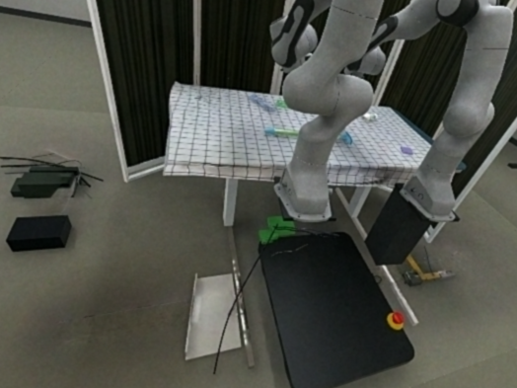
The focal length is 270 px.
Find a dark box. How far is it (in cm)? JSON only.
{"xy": [36, 229], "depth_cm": 127.8}
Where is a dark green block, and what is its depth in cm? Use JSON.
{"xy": [60, 184], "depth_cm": 149.5}
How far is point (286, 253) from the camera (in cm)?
142.7
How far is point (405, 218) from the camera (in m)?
1.065
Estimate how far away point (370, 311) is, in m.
1.274
